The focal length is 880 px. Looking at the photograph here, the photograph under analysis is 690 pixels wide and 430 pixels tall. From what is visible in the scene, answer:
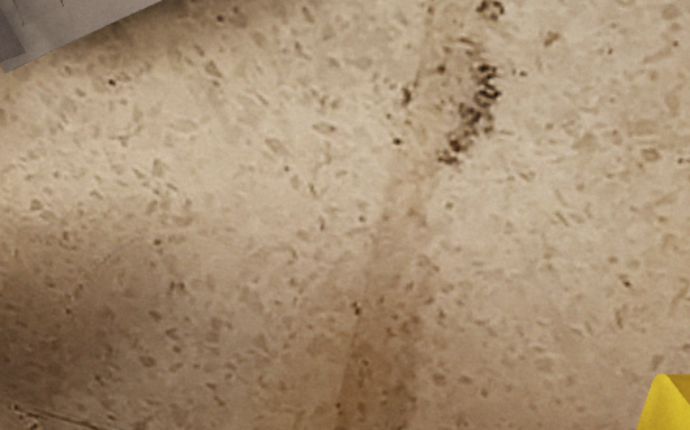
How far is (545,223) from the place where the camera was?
1.167 ft

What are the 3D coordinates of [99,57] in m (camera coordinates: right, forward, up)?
(-0.102, 0.368, 0.065)

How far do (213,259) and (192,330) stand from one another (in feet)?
0.11

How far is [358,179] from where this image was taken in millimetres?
363

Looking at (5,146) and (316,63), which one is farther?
(5,146)

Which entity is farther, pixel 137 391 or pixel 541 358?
pixel 137 391

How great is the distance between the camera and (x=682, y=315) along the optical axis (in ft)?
1.17

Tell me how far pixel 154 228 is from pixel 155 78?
0.06m

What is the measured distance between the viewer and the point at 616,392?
1.207 ft

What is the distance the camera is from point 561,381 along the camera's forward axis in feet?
1.22

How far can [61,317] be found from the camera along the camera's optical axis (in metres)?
0.40

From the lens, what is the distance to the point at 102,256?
1.277 feet

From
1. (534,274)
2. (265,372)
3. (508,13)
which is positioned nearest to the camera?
(508,13)

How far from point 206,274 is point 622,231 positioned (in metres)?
0.17

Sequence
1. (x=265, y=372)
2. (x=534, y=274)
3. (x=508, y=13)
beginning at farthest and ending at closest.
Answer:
(x=265, y=372), (x=534, y=274), (x=508, y=13)

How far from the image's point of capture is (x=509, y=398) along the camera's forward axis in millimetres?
376

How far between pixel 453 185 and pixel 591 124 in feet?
0.19

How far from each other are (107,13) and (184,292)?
0.12 m

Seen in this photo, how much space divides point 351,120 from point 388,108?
1.6 centimetres

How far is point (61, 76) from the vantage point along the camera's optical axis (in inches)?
14.67

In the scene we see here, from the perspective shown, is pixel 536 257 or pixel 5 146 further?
pixel 5 146

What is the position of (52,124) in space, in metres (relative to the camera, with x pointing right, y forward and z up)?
(-0.125, 0.378, 0.039)

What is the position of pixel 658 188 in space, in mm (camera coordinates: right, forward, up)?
(123, 346, 11)
